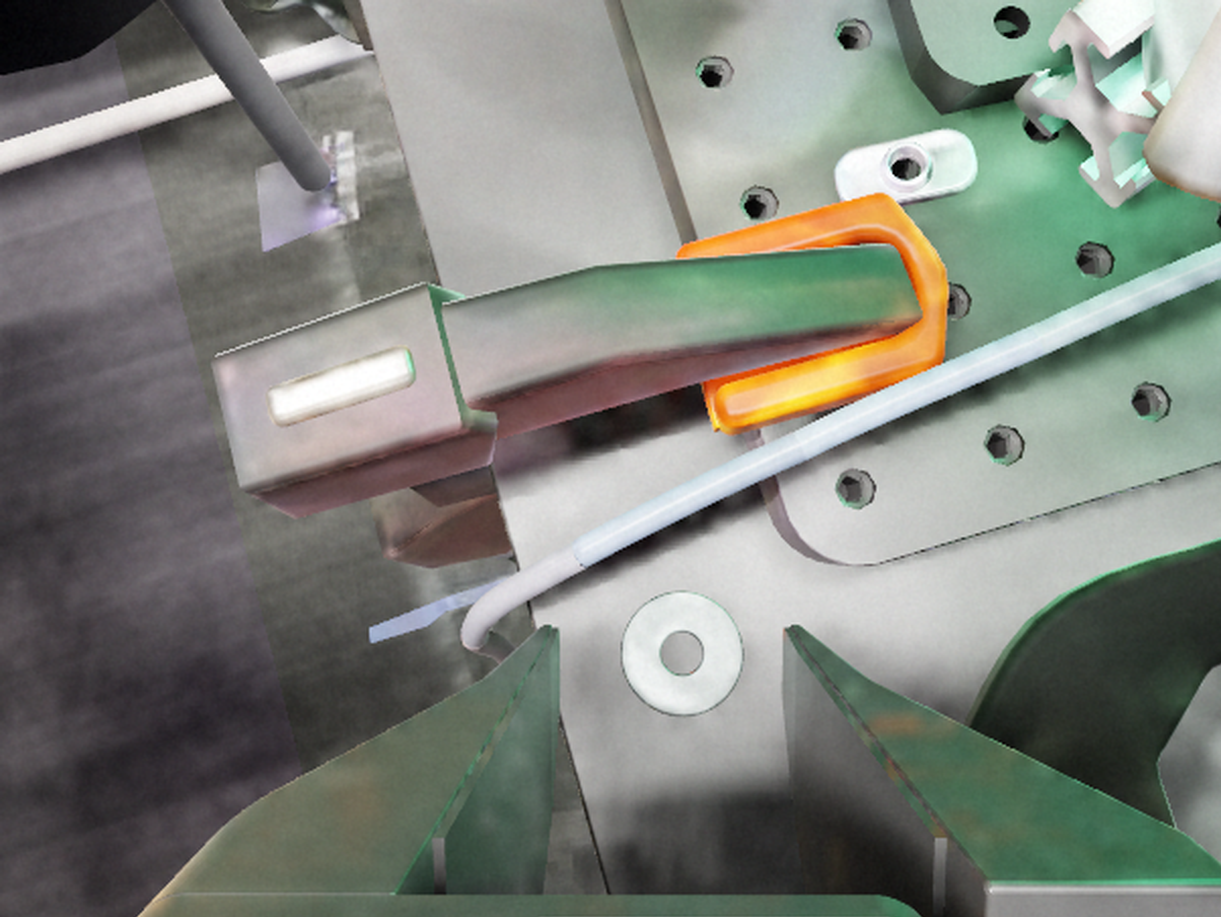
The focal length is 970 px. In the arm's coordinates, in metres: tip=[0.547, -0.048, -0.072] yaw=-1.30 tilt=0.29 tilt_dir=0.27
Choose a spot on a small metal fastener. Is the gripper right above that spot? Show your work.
Small metal fastener: pixel (956, 161)
Spot straight below the gripper: (669, 663)
Offset right in the picture ~ 0.048 m
Offset up in the picture ~ 0.083 m
Picture right, in the arm's axes = (cos(yaw), sin(yaw)) = (cos(-1.30), sin(-1.30)) = (0.267, -0.964)
Picture up, in the arm's axes = (-sin(yaw), cos(yaw)) = (0.964, 0.267)
Move = offset right * picture right + offset up * picture up = 0.048 * (0.267, -0.964) + 0.083 * (0.964, 0.267) = (0.093, -0.024) m
New position = tip + move = (0.547, -0.048) + (0.093, -0.024) = (0.640, -0.072) m
Length of the move = sqrt(0.093**2 + (-0.024)**2) = 0.096 m
Lined up (within 0.02 m)? 0.096 >= 0.02, so no
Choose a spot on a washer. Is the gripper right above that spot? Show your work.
Washer: pixel (721, 638)
Spot straight below the gripper: (669, 663)
Offset right in the picture ~ 0.008 m
Offset up in the picture ~ 0.004 m
Picture right, in the arm's axes = (cos(yaw), sin(yaw)) = (cos(-1.30), sin(-1.30)) = (0.267, -0.964)
Picture up, in the arm's axes = (-sin(yaw), cos(yaw)) = (0.964, 0.267)
Move = offset right * picture right + offset up * picture up = 0.008 * (0.267, -0.964) + 0.004 * (0.964, 0.267) = (0.006, -0.007) m
New position = tip + move = (0.547, -0.048) + (0.006, -0.007) = (0.553, -0.055) m
Length of the move = sqrt(0.006**2 + (-0.007)**2) = 0.009 m
Lined up (within 0.02 m)? 0.009 < 0.02, so yes
